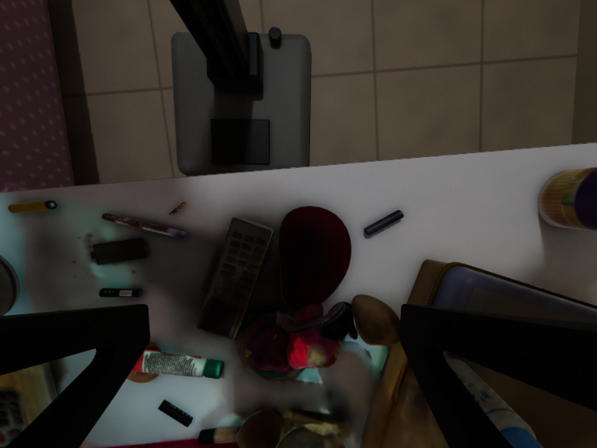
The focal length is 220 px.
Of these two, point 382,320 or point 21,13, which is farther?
point 21,13

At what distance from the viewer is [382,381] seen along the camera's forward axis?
0.872 ft

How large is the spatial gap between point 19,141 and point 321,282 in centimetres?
96.8

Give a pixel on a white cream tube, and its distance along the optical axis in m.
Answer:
(155, 365), 0.254 m

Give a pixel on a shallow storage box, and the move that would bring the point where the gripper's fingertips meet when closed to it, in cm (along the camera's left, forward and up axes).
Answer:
(385,386), offset (-10.8, 17.6, -15.2)

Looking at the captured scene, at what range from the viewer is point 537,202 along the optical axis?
253 millimetres

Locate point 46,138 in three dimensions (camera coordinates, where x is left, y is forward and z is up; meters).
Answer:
(0.806, 0.707, 0.275)

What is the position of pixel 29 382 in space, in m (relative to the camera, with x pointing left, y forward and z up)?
(0.303, 0.249, -0.178)

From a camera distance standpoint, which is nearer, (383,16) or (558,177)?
(558,177)

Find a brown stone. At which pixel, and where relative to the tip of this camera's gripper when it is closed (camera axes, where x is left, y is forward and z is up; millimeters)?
(373, 311), offset (-87, 153, -57)

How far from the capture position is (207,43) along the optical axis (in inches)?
21.09

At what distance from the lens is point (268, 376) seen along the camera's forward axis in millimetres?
264

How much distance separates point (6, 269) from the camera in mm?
251

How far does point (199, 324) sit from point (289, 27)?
113.0 cm

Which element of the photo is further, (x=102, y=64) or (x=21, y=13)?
(x=102, y=64)

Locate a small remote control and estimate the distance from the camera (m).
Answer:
(245, 271), 0.240 m

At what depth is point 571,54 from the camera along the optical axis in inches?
36.44

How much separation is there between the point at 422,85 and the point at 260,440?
1217 millimetres

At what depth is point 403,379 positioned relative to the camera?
0.739ft

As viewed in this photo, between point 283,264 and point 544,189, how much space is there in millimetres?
303

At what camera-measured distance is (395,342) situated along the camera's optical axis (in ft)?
0.770
